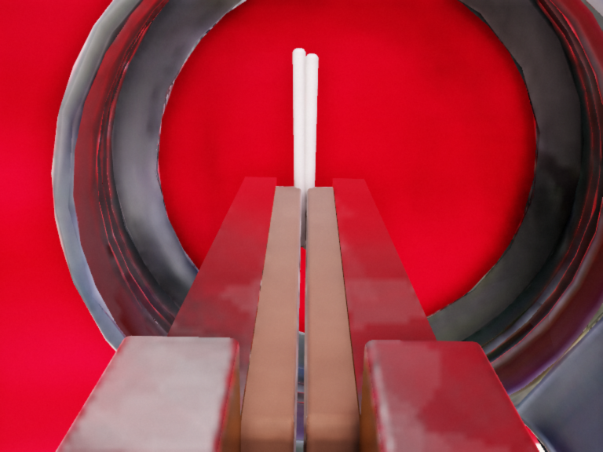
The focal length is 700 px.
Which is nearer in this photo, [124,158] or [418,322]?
[418,322]

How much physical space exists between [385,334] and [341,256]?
0.54 inches

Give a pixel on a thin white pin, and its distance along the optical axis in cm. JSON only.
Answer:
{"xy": [298, 137], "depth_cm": 7.9}

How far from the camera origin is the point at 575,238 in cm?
9.8

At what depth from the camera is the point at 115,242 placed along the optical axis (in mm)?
96

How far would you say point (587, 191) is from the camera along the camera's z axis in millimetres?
98

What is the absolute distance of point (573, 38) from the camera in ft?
0.28

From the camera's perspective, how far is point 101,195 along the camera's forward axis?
0.09 metres

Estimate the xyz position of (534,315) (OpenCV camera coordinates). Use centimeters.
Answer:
(3.3, 1.3, 10.0)

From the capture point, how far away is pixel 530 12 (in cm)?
9.3

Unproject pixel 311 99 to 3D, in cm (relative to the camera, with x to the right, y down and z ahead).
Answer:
(0.1, -1.4, 7.7)

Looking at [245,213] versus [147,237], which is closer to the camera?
[245,213]

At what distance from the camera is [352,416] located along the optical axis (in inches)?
1.57

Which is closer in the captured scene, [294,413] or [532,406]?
[294,413]

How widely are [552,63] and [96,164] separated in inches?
2.46

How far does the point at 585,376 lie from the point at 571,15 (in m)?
0.04

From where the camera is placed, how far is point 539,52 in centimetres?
9.5
